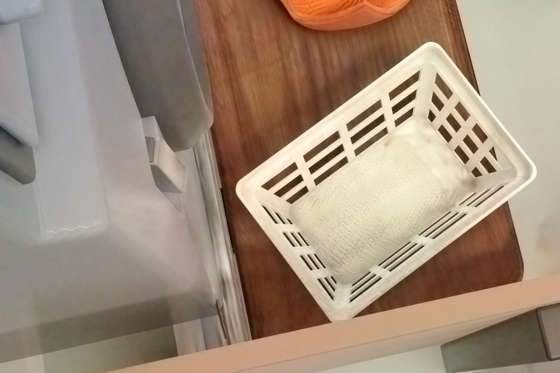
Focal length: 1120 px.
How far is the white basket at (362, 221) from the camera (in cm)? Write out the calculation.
Actual span ≈ 14.7 cm
Edges: (284, 257), (487, 105)
Apparent span = √((487 − 284)² + (257 − 105)²) = 254 px
Depth = focal length × actual span / apparent span = 1120 × 14.7 / 254 = 64.8 cm
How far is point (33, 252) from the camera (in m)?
0.31
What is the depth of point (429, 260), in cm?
68.4
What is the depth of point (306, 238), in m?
0.69
